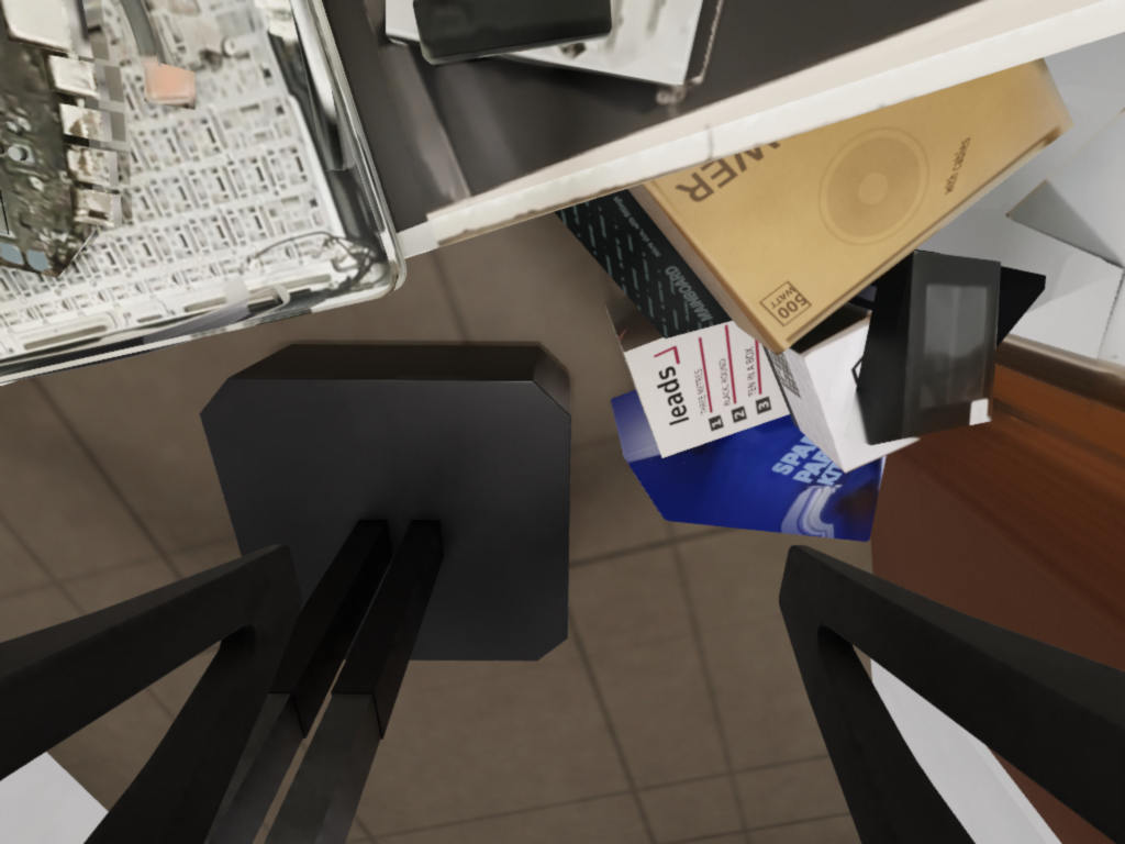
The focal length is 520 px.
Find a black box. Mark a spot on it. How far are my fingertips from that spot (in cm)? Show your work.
Where the fingertips would meet: pixel (539, 572), depth ≈ 10.0 cm
Black box: pixel (934, 303), depth ≈ 51.0 cm
Ahead = object depth − fingertip depth = 51.0 − 10.0 = 41.0 cm
Right of the fingertips ≈ 37.2 cm
Down from the fingertips ≈ -14.6 cm
Total distance = √(ahead² + right² + down²) = √(41.0² + 37.2² + (-14.6)²) = 57.3 cm
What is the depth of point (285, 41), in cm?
21.5
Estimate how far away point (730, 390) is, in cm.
71.9
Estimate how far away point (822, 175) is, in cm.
37.7
